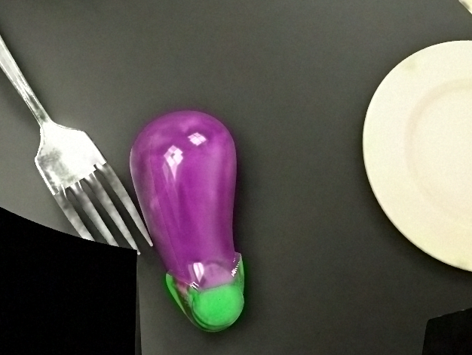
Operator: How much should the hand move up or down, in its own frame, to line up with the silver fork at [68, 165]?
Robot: 4.3 centimetres down
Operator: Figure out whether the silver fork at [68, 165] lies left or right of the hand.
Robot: left
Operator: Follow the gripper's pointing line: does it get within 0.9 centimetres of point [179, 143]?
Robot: nope
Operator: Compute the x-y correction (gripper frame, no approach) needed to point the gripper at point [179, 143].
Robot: 0.9 centimetres left / 2.2 centimetres down
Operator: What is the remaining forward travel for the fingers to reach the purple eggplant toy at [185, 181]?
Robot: 12.4 centimetres
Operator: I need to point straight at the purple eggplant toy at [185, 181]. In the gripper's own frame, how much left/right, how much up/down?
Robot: 0.6 centimetres left / 3.3 centimetres down
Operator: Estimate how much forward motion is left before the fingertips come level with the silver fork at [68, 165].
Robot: 15.8 centimetres
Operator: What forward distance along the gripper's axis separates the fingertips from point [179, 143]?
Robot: 13.1 centimetres
